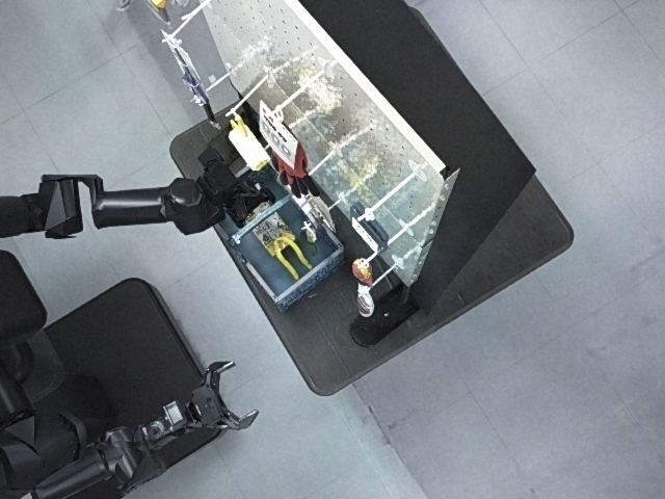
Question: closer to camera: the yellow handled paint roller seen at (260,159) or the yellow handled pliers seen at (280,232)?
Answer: the yellow handled paint roller

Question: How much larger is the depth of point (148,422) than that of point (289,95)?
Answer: about 1.12 m

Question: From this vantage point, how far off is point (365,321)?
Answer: about 1.95 m

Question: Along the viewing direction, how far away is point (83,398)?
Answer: about 2.26 m

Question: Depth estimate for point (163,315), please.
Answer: about 2.53 m

